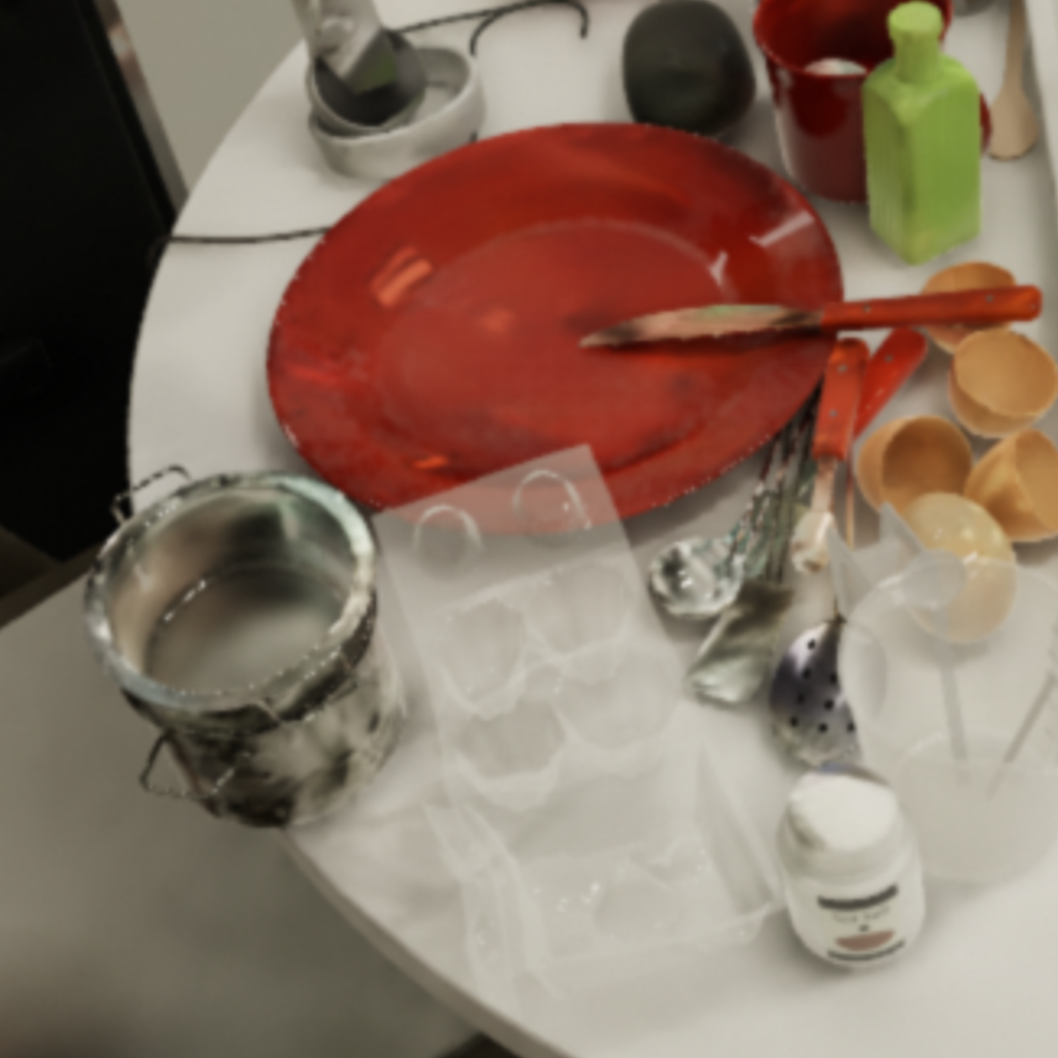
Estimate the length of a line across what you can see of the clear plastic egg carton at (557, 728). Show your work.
Actual span ≈ 9.4 cm
Edges: (441, 769), (690, 683)
Span in the image = √((690 - 441)² + (769 - 683)²) = 263 px
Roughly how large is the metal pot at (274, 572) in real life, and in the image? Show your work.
Actual span ≈ 10.4 cm
Edges: (85, 592), (366, 609)
Span in the image = √((366 - 85)² + (609 - 592)²) = 282 px
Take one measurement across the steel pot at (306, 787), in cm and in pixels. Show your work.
Actual span ≈ 10.7 cm
Edges: (140, 785), (401, 681)
Span in the image = √((401 - 140)² + (785 - 681)²) = 281 px
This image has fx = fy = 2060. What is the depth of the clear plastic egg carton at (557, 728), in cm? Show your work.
Depth = focal length · actual span / span in the image = 2060 · 9.4 / 263 = 73.6 cm
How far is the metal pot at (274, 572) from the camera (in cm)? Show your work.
Depth = focal length · actual span / span in the image = 2060 · 10.4 / 282 = 76.0 cm
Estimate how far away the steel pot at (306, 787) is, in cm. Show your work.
Depth = focal length · actual span / span in the image = 2060 · 10.7 / 281 = 78.4 cm
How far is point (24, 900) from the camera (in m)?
1.098
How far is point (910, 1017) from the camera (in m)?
0.683
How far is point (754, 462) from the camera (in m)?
0.862
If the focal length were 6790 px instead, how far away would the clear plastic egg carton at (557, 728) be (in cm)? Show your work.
Depth = focal length · actual span / span in the image = 6790 · 9.4 / 263 = 242.7 cm
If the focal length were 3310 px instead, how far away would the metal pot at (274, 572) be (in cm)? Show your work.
Depth = focal length · actual span / span in the image = 3310 · 10.4 / 282 = 122.1 cm
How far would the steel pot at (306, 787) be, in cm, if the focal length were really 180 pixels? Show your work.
Depth = focal length · actual span / span in the image = 180 · 10.7 / 281 = 6.9 cm
